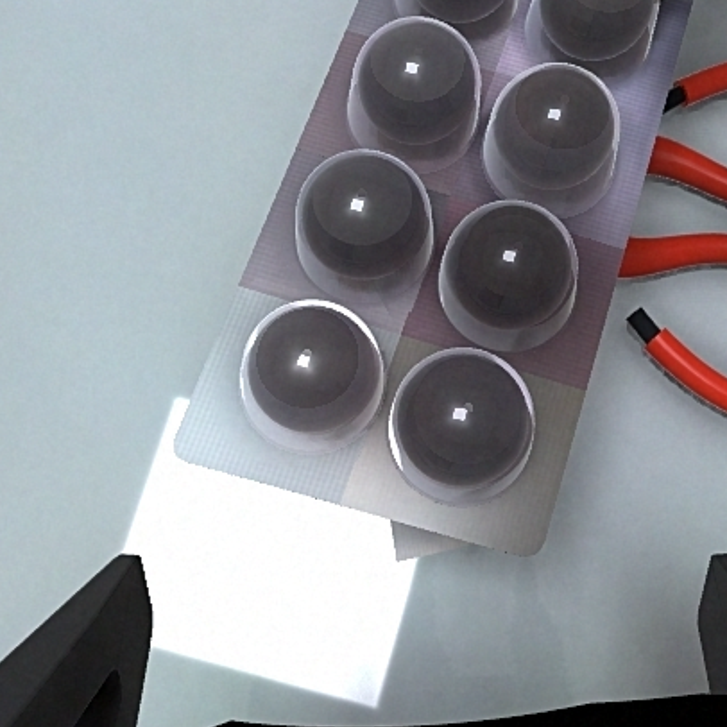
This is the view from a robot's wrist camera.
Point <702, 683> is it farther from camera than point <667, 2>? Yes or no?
yes
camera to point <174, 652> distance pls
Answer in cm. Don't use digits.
twenty-three centimetres
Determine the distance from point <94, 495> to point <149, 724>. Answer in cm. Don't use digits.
six centimetres
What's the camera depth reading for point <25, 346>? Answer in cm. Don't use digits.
twenty-five centimetres
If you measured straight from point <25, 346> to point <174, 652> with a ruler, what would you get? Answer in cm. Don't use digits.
nine centimetres
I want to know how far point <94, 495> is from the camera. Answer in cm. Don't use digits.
twenty-four centimetres
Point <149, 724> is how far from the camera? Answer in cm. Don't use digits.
twenty-three centimetres
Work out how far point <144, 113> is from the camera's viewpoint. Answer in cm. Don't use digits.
twenty-six centimetres
